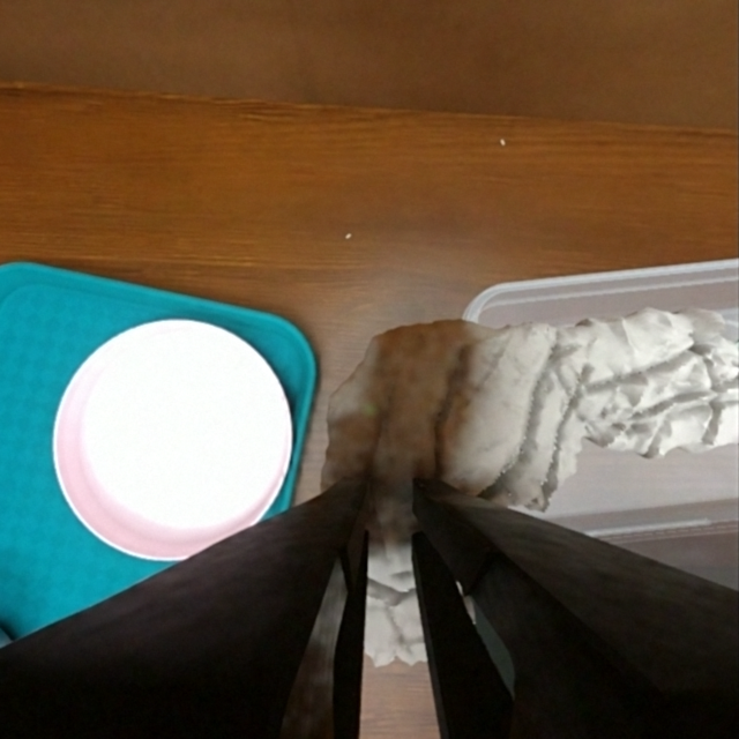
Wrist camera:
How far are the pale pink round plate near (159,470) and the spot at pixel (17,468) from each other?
~0.124 meters

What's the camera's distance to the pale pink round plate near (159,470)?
~0.233 meters

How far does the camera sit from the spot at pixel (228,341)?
~0.234 meters

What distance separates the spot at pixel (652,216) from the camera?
~0.253 meters

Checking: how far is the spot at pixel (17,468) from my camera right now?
~0.236 meters

